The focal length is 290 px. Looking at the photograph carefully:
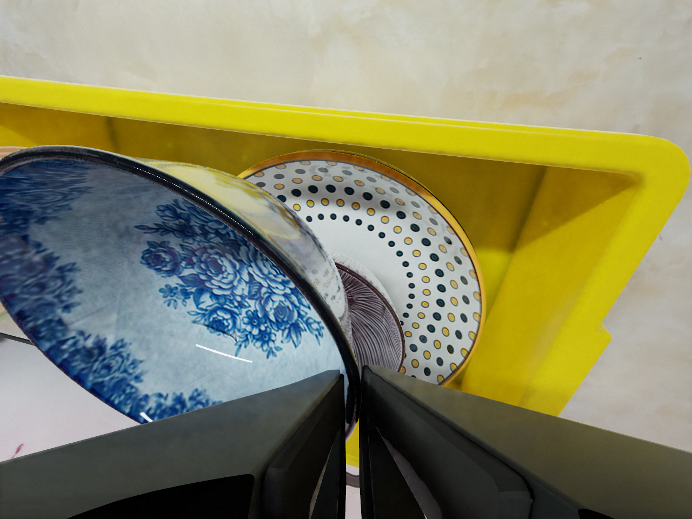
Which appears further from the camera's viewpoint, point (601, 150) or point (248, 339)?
point (248, 339)

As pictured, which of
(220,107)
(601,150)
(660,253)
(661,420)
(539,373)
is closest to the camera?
(601,150)

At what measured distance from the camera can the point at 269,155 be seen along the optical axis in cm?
22.6

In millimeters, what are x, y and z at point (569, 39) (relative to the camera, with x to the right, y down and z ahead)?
(124, -122, 160)

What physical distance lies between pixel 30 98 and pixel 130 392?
0.15 m

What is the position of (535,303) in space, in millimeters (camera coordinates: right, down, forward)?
(107, 25, 164)

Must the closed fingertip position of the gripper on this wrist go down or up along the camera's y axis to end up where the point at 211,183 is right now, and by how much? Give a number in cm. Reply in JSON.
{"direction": "up", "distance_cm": 5.4}

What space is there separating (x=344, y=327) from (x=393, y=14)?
0.649 ft

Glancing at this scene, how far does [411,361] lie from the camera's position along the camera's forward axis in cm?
22.9

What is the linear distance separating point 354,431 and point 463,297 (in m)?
0.14

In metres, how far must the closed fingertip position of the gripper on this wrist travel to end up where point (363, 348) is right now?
0.13

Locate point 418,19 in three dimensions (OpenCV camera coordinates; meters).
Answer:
(0.043, -0.143, 0.172)

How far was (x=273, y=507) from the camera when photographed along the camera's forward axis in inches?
0.57

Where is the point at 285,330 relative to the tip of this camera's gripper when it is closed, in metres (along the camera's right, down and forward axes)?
(-0.030, -0.006, 0.052)

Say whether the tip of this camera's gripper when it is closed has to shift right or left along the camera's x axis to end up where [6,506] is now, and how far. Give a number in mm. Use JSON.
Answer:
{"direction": "left", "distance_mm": 16}

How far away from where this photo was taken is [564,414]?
0.903 feet

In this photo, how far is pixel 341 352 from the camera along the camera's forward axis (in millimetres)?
64

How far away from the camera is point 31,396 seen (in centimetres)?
45.4

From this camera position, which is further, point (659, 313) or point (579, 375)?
point (659, 313)

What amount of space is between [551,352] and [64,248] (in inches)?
8.02

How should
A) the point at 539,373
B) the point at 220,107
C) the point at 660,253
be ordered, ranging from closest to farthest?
the point at 220,107, the point at 539,373, the point at 660,253

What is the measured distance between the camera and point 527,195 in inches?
7.67

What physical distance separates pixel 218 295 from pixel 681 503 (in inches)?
5.64

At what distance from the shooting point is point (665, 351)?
22.4 centimetres

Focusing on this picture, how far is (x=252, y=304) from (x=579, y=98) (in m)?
0.22

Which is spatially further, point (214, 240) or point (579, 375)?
point (579, 375)

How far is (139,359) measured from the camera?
12.3 centimetres
